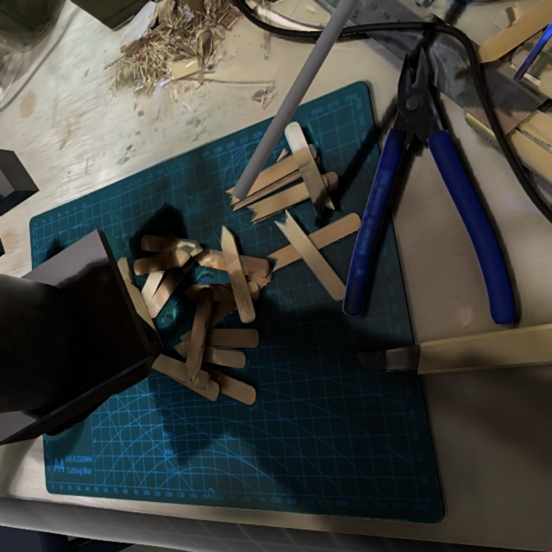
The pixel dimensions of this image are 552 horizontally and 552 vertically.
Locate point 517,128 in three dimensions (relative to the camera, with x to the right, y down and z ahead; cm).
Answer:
(11.2, -6.8, 21.4)

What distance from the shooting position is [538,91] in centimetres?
20.5

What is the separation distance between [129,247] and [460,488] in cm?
25.5

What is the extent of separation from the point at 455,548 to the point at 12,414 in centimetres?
22.2

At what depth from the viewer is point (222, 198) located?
0.295 m

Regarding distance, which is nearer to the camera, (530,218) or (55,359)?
(55,359)

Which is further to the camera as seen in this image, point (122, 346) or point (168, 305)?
point (168, 305)

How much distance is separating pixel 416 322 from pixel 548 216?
0.247 feet

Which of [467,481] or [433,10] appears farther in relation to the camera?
[433,10]

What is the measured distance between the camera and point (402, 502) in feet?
0.747

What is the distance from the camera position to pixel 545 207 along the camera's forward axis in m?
0.198

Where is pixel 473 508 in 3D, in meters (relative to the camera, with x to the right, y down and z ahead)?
(0.091, 0.107, 0.214)

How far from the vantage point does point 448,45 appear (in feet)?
0.743

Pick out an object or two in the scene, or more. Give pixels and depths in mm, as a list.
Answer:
- yellow craft knife (455,356): 213 mm
- black power cord (535,195): 201 mm
- blue pliers (417,107): 226 mm
- wooden stick (201,383): 282 mm
- forked offcut (304,246): 258 mm

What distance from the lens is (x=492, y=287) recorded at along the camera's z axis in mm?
207

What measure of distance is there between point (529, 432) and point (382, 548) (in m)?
0.108

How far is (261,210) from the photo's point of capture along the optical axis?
0.273m

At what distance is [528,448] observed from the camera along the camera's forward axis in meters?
0.204
